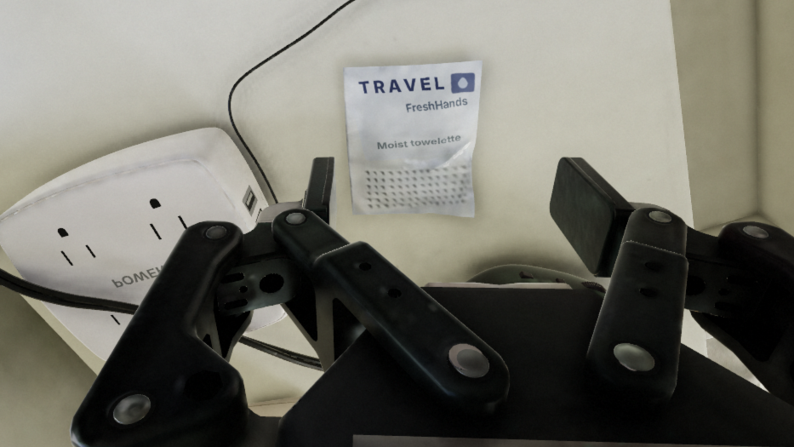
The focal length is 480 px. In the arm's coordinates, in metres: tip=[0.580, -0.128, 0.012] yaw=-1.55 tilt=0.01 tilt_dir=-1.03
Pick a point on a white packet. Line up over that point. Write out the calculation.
White packet: at (434, 140)
Where the gripper would land: (422, 120)
Offset right in the image ~ 0.006 m
Offset up in the image ~ -0.009 m
Image right, in the arm's axes = (cos(yaw), sin(yaw)) = (cos(-1.55), sin(-1.55)) = (0.021, -1.000)
Image up, in the arm's axes = (-sin(yaw), cos(yaw)) = (1.000, 0.021)
Move = offset right * image right + offset up * image up = 0.006 * (0.021, -1.000) + (-0.009) * (1.000, 0.021) = (-0.009, -0.006) m
Goal = tip + move = (0.580, -0.128) + (-0.009, -0.006) = (0.571, -0.134) m
Distance to move = sqrt((-0.009)**2 + (-0.006)**2) = 0.011 m
Lined up to begin with (within 0.02 m)? 0.011 < 0.02, so yes
